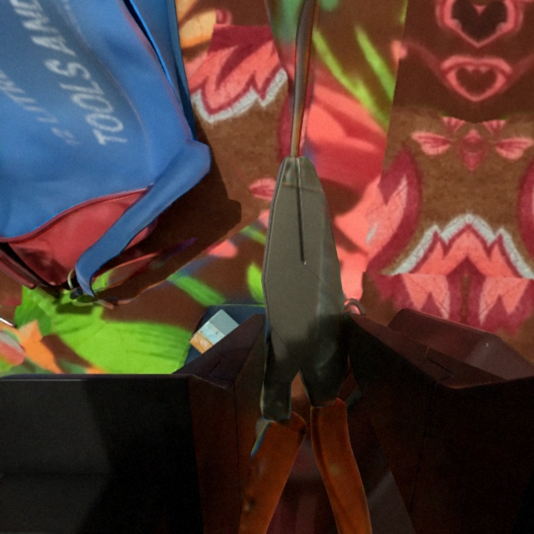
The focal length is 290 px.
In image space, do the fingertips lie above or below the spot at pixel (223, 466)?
The fingertips appear above the spot at pixel (223, 466) in the picture.

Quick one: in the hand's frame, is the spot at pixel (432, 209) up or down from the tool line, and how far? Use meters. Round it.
For the arm to point straight at the spot at pixel (432, 209), its up/down shift in the gripper's frame is 0.03 m up.

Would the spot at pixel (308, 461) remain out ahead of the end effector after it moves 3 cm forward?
yes

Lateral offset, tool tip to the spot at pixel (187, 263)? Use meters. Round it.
Roughly 0.08 m left for the spot at pixel (187, 263).

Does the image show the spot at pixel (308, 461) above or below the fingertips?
In the image, the spot at pixel (308, 461) is below the fingertips.

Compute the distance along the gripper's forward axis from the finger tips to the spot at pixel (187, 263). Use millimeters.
Roughly 124 mm.

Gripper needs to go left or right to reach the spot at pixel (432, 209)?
Should be right.

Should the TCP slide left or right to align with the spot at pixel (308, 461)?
Confirmed: right.

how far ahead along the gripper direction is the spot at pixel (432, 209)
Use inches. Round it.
About 6 in.

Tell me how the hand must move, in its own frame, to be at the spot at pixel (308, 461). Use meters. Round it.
Using the gripper's own axes, the move from the fingertips to the spot at pixel (308, 461) is 0.02 m right, 0.14 m down and 0.06 m forward.

